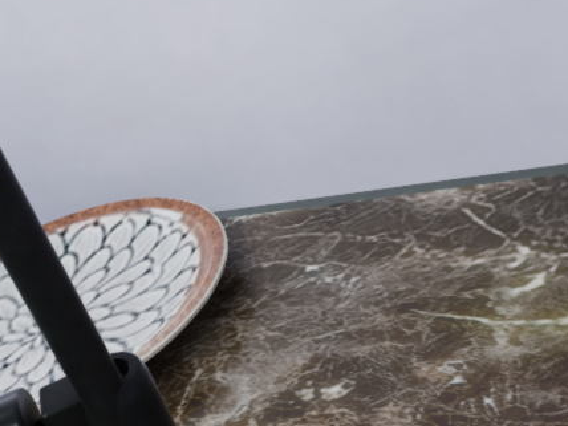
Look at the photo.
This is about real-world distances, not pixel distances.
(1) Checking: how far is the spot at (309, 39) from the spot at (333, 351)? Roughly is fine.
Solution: 20 centimeters
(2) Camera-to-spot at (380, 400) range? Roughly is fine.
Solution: 45 centimeters
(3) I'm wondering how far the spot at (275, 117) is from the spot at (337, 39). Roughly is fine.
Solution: 7 centimeters
